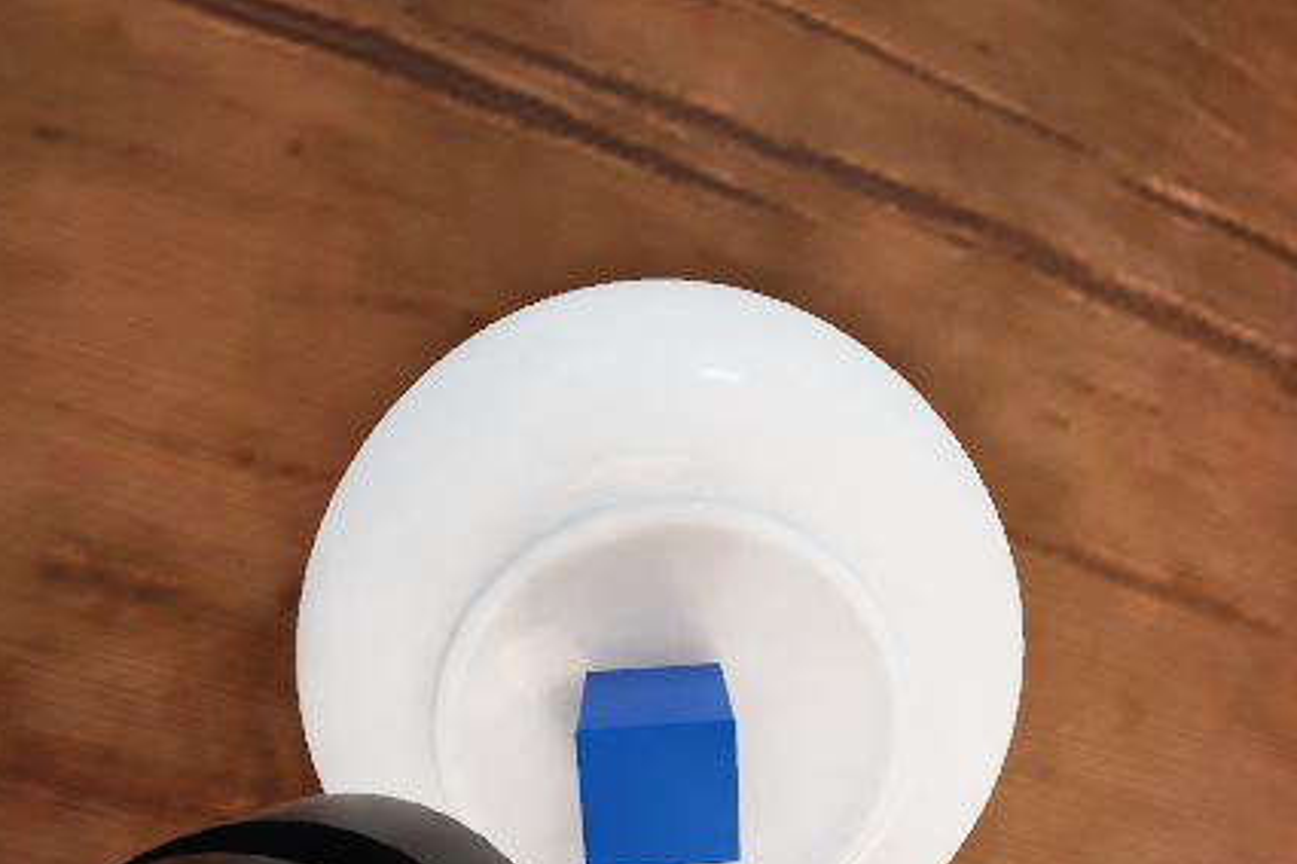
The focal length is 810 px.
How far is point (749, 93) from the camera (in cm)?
14.9
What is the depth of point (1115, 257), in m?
0.161
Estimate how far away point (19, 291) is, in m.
0.146
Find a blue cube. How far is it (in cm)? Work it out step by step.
Location: (639, 761)
Edges: (577, 774), (738, 761)
Size in pixels = √((738 − 577)² + (774 − 761)²) = 162 px
Actual size ≈ 1.9 cm
Depth = focal length × actual size / size in pixels = 810 × 1.9 / 162 = 9.5 cm
